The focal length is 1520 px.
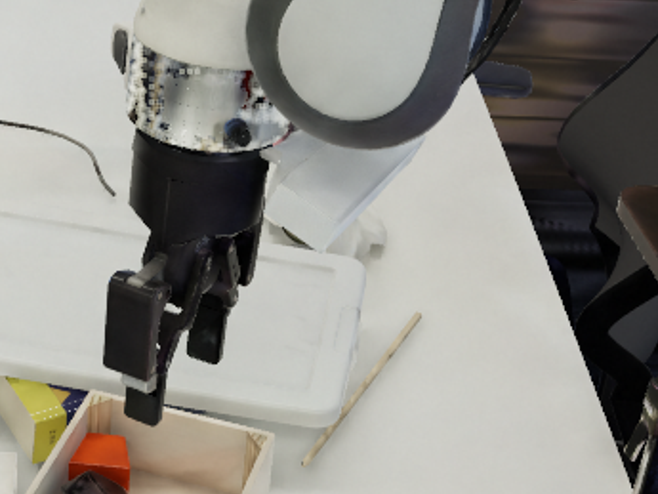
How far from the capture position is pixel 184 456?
1056 mm

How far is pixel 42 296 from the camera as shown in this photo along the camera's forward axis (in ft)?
3.75

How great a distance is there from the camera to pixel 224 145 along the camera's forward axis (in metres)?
0.78

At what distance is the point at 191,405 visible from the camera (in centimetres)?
107.0

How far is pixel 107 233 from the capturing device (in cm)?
122.1

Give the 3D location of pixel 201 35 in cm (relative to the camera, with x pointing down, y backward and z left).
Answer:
(-10.5, -75.1, 6.3)

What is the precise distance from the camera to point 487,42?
3.089ft

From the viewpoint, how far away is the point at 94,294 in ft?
3.78

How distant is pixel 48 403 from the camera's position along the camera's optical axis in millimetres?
1060

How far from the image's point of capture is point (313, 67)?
650 mm
